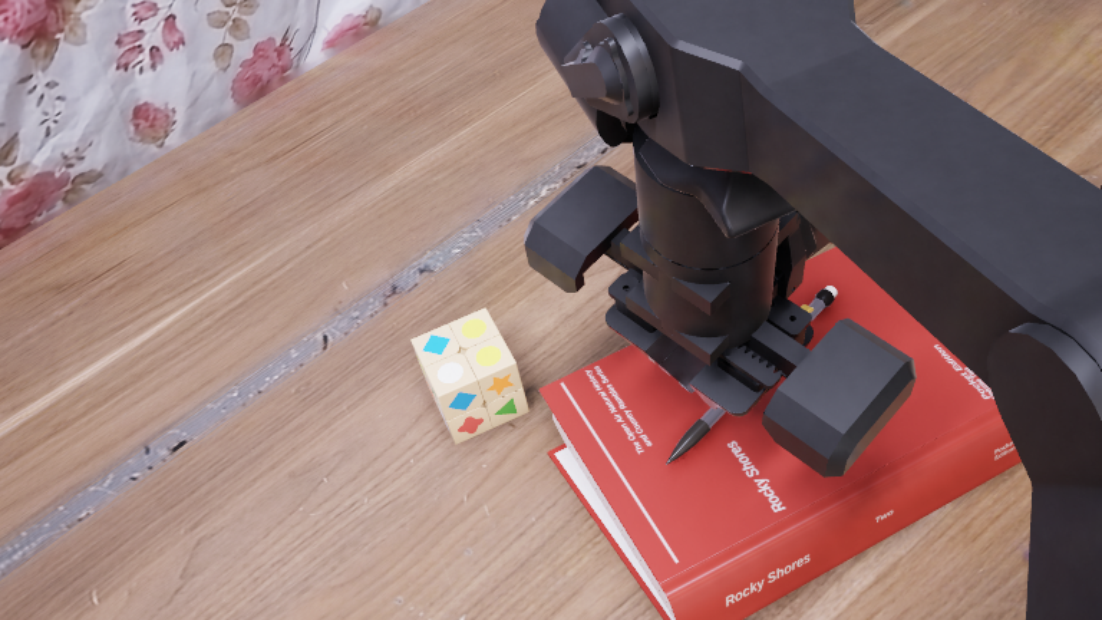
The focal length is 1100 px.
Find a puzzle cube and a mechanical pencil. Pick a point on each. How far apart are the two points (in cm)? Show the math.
Puzzle cube: at (478, 392), depth ≈ 63.7 cm
Mechanical pencil: at (712, 416), depth ≈ 59.3 cm
Difference in the image plane ≈ 12.9 cm
Depth difference = 63.7 − 59.3 = 4.4 cm
Straight-line distance = √(difference in the image plane² + depth difference²) = √(12.9² + 4.4²) = 13.6 cm
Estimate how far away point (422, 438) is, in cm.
66.9
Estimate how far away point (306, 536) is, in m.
0.636
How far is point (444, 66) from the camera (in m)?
0.916
